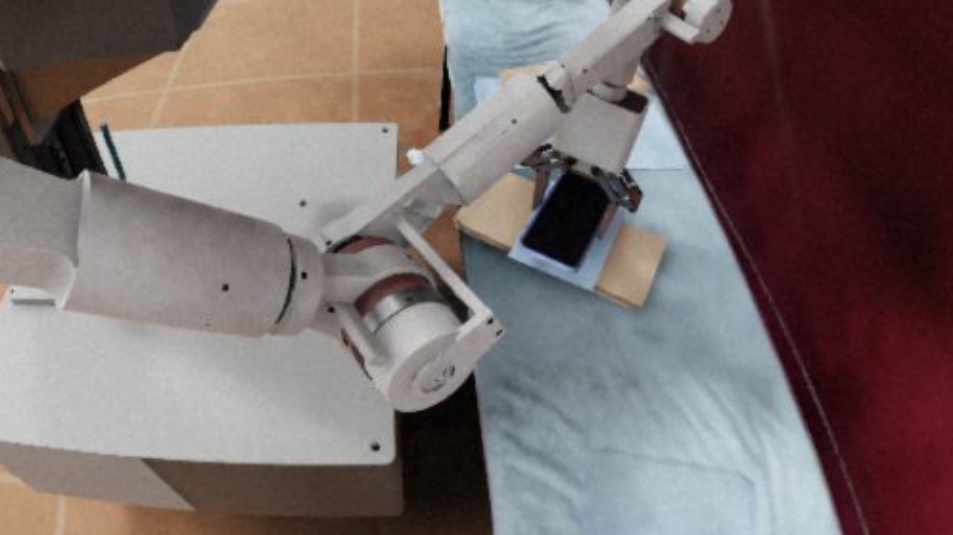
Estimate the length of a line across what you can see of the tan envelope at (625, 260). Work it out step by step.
True span ≈ 6.1 cm
Edges: (608, 253), (653, 272)
Span in the image = √((653 - 608)² + (272 - 253)²) = 49 px
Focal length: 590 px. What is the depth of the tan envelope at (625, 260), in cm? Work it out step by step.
Distance = focal length · true span / span in the image = 590 · 6.1 / 49 = 73.4 cm
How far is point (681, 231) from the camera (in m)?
0.781
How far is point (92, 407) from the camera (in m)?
0.523
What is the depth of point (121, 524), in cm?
77.2
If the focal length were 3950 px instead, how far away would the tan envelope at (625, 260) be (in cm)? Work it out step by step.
Distance = focal length · true span / span in the image = 3950 · 6.1 / 49 = 491.7 cm
